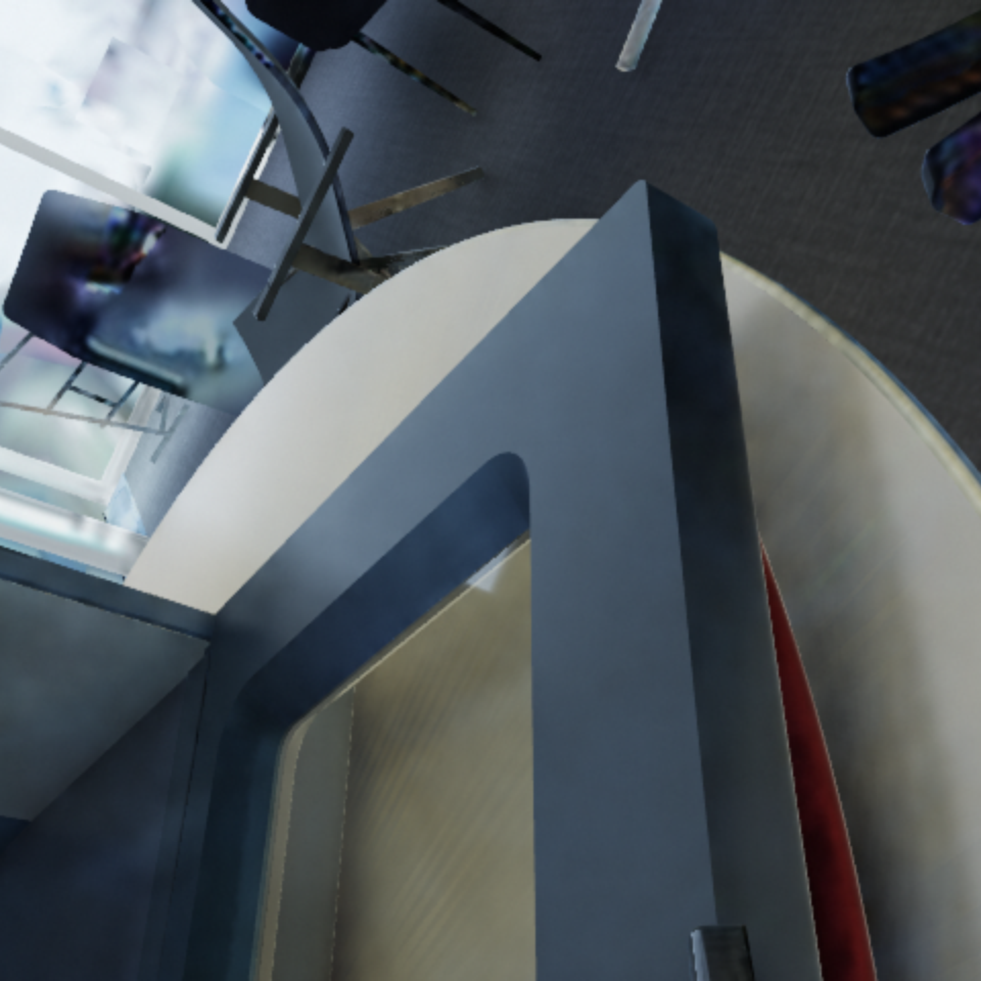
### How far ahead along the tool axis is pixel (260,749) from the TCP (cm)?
It's 24.0 cm.

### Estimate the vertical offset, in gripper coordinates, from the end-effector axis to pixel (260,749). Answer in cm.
Shift 4.0 cm down.

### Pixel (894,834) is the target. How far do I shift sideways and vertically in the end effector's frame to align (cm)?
To center pixel (894,834) on the tool axis, the gripper moves 1.8 cm to the right and 1.2 cm down.

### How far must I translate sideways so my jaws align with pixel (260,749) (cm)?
My estimate is 14.8 cm to the left.

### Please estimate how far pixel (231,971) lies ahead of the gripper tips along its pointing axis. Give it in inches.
Close to 7.7 in.

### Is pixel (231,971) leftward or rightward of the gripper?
It's left for pixel (231,971).

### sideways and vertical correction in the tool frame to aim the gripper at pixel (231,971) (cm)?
Go 14.4 cm to the left and 9.1 cm down.

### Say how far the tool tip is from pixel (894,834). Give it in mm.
About 93 mm straight-line.

